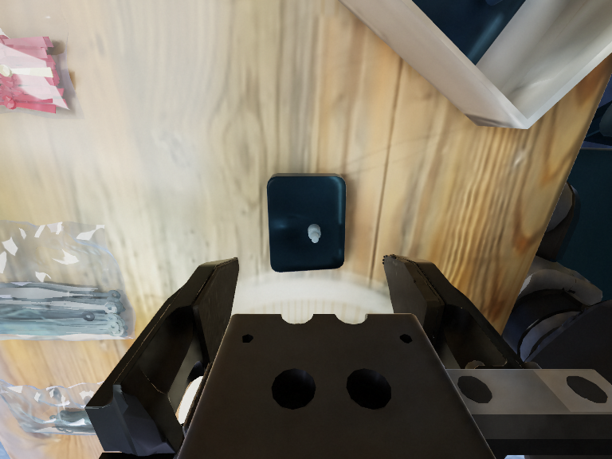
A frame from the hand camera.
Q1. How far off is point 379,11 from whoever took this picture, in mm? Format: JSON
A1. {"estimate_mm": 113}

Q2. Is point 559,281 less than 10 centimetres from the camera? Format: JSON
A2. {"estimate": false}

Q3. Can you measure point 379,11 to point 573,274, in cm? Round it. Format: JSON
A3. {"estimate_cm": 36}

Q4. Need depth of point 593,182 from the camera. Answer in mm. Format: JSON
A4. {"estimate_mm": 539}

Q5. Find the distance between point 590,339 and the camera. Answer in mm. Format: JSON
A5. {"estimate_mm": 209}

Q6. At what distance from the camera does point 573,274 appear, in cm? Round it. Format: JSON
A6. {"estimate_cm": 30}

